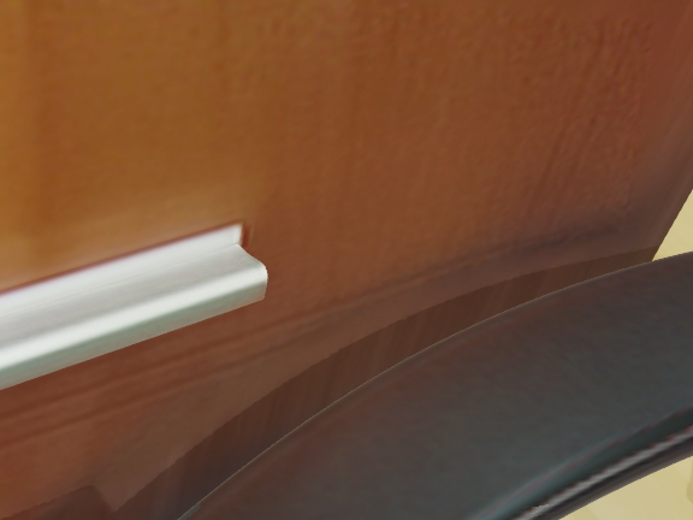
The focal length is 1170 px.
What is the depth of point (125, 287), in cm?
26.9
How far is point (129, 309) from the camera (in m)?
0.261
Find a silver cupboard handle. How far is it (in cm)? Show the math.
Location: (61, 330)
Endpoints: (25, 309), (46, 374)
Size in the image = √((46 - 25)² + (374 - 309)²) = 68 px
Physical size ≈ 1.6 cm
Depth = focal length × physical size / size in the image = 1170 × 1.6 / 68 = 27.5 cm
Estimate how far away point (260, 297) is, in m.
0.281
